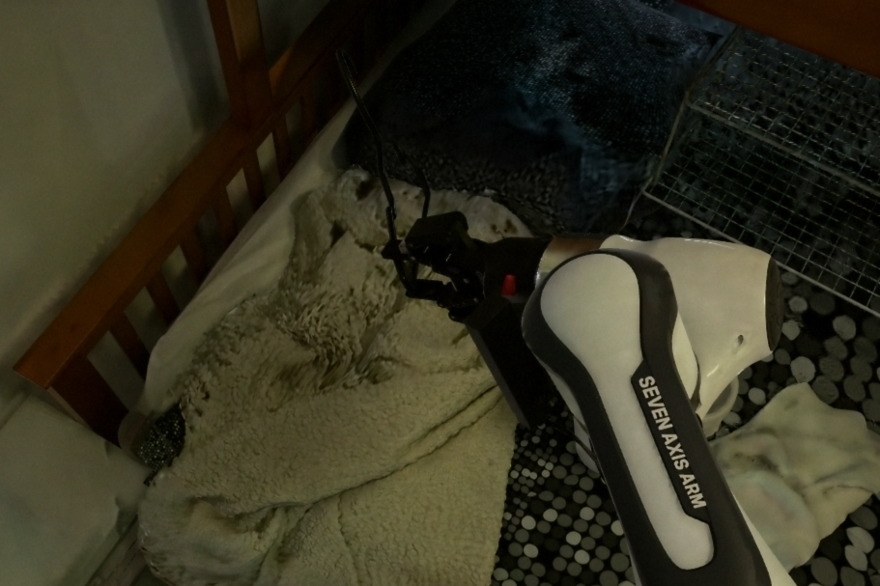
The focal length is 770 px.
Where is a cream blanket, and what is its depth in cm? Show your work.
Location: (339, 404)
Edge pixels: (192, 360), (507, 477)
Size in the image = sqrt((507 - 192)**2 + (477 - 360)**2) = 336 px
Physical size ~ 55.1 cm
Depth = focal length * physical size / size in the image = 770 * 55.1 / 336 = 126.3 cm
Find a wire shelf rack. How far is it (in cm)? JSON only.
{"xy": [696, 81], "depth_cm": 112.9}
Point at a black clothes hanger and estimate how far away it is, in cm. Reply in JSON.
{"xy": [342, 60], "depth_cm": 83.7}
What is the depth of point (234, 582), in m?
1.283
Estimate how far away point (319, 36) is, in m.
1.444
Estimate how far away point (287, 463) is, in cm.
117.9
